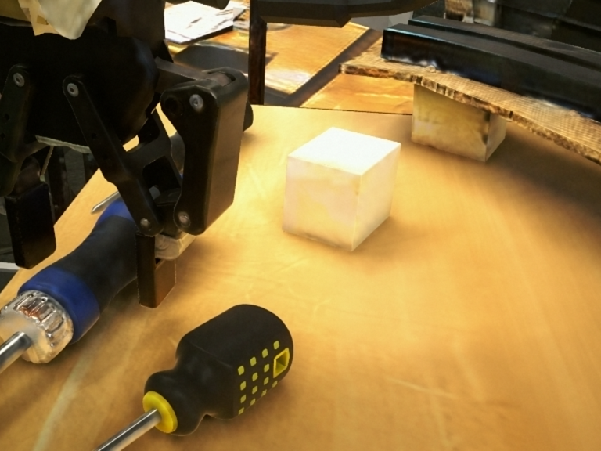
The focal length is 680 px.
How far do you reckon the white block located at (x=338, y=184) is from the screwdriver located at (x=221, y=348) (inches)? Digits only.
5.4
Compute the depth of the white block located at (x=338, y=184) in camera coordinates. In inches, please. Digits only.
14.0
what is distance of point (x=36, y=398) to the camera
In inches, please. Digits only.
10.2
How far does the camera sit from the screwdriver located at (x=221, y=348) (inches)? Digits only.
9.6
